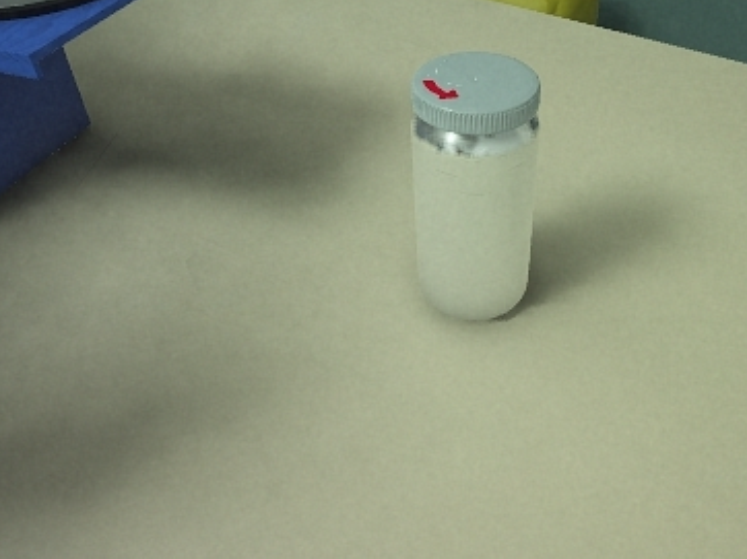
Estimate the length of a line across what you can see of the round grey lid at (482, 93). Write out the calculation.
True span ≈ 5.0 cm
Edges: (411, 93), (540, 93)
Span in the image = 540 - 411 = 129 px
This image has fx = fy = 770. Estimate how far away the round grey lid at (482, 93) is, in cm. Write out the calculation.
Depth = focal length * true span / span in the image = 770 * 5.0 / 129 = 29.8 cm
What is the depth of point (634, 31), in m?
1.082
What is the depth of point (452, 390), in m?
0.328
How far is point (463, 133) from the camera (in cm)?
28.9
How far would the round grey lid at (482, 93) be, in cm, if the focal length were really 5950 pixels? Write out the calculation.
Depth = focal length * true span / span in the image = 5950 * 5.0 / 129 = 230.6 cm
